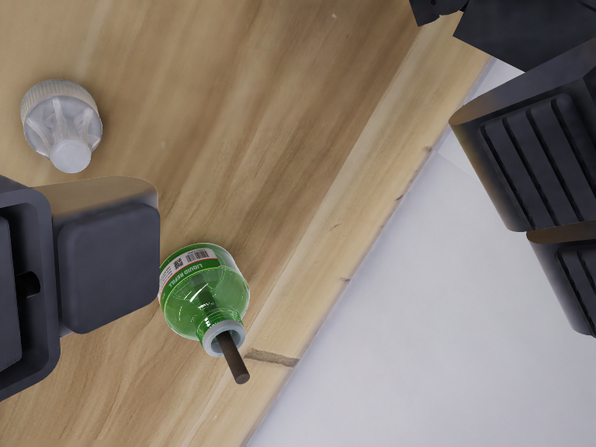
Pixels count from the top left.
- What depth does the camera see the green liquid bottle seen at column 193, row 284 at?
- The depth is 0.252 meters.
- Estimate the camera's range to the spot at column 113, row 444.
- Close to 0.336 meters.
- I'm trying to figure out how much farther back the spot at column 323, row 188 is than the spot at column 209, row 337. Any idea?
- Approximately 0.052 meters.
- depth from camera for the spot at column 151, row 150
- It's 0.236 meters away.
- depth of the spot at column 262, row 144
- The spot at column 262, row 144 sits about 0.260 meters away.
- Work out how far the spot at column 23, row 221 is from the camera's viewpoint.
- Somewhere near 0.076 meters.
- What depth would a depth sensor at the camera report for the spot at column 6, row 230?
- Somewhere near 0.071 meters.
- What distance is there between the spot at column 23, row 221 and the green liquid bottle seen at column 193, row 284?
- My estimate is 0.178 meters.
